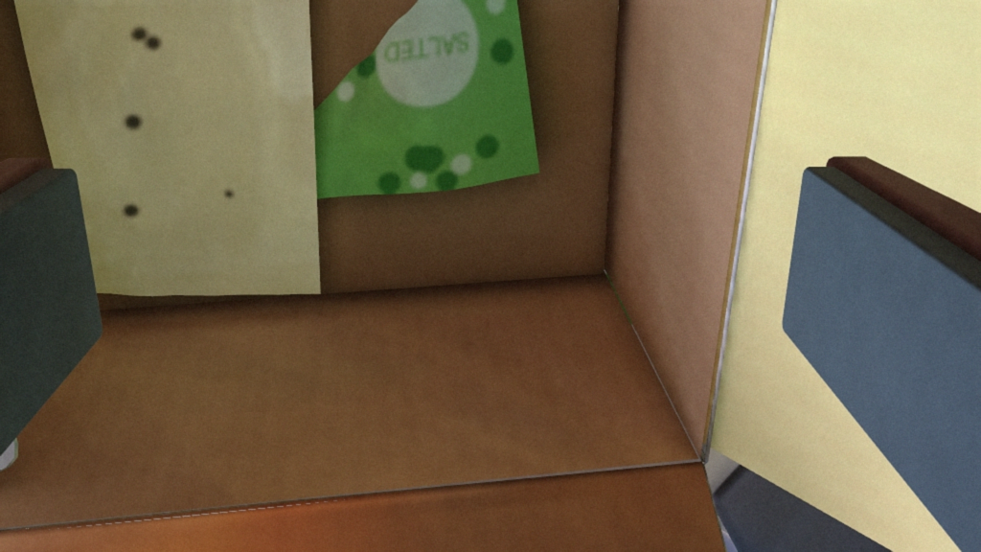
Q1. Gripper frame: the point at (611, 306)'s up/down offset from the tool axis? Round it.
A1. Down: 4 inches.

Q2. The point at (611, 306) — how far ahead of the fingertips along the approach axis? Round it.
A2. 8 inches.

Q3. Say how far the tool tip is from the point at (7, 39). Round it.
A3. 9 inches.

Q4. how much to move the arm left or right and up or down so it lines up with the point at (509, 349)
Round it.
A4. Right: 1 inch, down: 4 inches.

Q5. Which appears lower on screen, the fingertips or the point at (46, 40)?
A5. In the photo, the fingertips appear lower than the point at (46, 40).

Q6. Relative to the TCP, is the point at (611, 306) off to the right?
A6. Yep.

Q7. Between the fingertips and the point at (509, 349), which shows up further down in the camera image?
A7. The point at (509, 349) is further down in the camera image.

